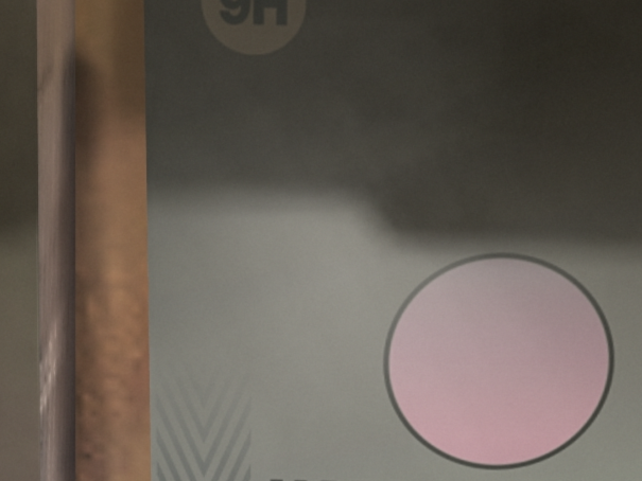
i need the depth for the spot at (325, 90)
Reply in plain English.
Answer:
Approximately 0.201m.
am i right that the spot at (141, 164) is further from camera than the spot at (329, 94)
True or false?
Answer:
true
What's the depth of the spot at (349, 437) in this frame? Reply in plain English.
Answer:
Close to 0.216m.
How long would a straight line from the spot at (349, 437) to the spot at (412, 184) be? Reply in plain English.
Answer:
Straight line: 0.045m.
